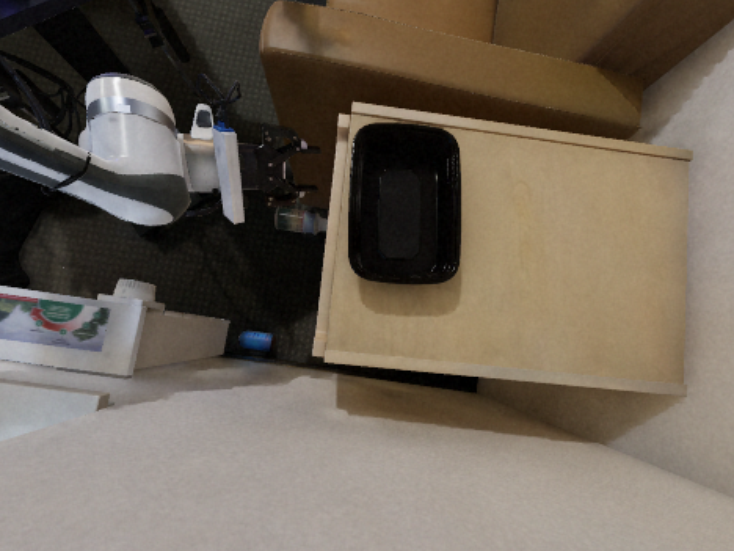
measured depth of the black tray seen at <402, 234>:
0.44m.
pixel <121, 520>/the spray bottle seen at <305, 218> closer to camera:
Pixel <121, 520>.
nearer to lens (pixel <700, 435> / pixel <44, 82>):
Pixel <700, 435>.
lens-to-pixel <193, 248> distance:
1.13m.
pixel <659, 355> z-depth:
0.44m.
pixel <333, 110> vs pixel <540, 138> nearer camera:
Pixel <540, 138>.
3D dist the spray bottle seen at <305, 218> to the black tray seen at <402, 234>:
0.75m.
